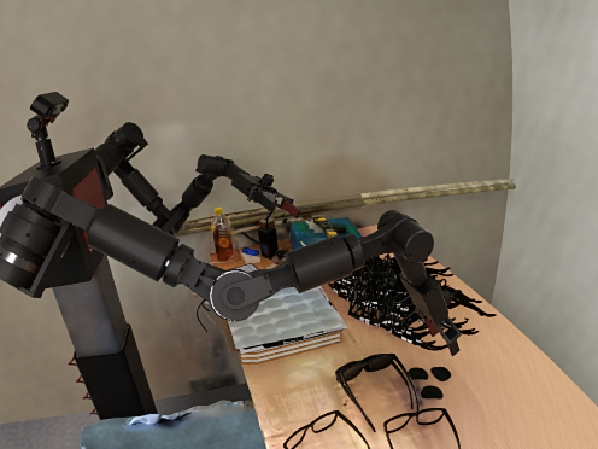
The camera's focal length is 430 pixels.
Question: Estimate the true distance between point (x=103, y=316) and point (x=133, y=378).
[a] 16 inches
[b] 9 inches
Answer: b

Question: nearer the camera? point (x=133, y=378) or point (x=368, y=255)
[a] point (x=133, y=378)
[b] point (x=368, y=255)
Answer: b

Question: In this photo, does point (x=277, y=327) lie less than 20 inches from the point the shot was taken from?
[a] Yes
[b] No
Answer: b

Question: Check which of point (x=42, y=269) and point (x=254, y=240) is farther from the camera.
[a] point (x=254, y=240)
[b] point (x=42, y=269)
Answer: a

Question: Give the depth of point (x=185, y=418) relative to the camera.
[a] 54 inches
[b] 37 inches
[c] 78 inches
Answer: b

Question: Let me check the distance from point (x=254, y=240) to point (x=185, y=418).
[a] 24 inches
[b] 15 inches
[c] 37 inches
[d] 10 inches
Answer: c

